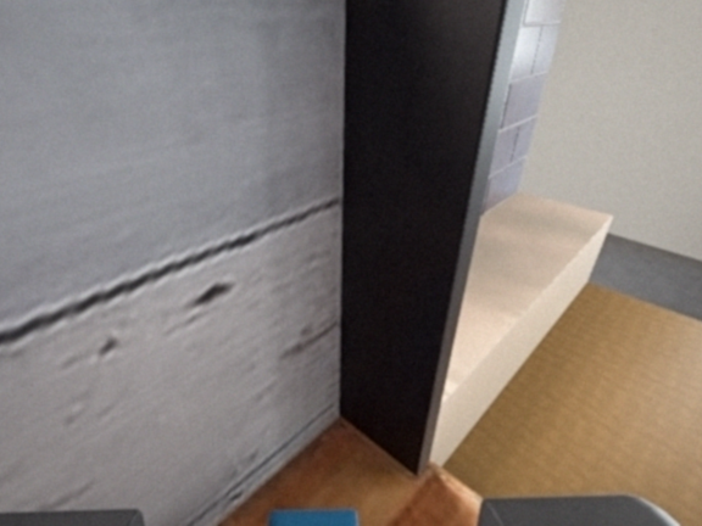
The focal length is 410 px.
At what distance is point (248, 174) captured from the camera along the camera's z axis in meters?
0.114

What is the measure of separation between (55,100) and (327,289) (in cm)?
11.0

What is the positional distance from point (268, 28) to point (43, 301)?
84 mm

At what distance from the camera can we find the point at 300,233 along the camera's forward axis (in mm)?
140

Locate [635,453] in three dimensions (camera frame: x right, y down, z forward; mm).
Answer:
(303, 205, 468)

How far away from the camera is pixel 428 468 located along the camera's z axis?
7.63 inches

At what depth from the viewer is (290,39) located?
0.358ft

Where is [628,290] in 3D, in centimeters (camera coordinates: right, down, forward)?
(103.7, 10.3, 164.3)

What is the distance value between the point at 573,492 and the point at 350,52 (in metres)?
0.474

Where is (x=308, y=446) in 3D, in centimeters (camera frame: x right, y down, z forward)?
(-2.1, 9.0, 20.0)

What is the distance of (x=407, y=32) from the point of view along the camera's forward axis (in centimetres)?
11.1

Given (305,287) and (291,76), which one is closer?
(291,76)

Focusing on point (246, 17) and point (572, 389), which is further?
point (572, 389)

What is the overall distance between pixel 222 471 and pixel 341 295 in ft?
0.275

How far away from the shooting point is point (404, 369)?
16.5 cm

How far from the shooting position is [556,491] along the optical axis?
0.427m

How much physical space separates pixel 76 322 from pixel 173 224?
0.032 m

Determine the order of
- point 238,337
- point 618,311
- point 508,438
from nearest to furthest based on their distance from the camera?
point 238,337
point 508,438
point 618,311

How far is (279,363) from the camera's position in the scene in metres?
0.159

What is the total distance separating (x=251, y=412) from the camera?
15.6 cm

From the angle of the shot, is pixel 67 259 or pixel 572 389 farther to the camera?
pixel 572 389

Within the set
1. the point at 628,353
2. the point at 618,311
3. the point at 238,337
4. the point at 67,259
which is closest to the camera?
the point at 67,259

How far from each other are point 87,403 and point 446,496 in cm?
15.2
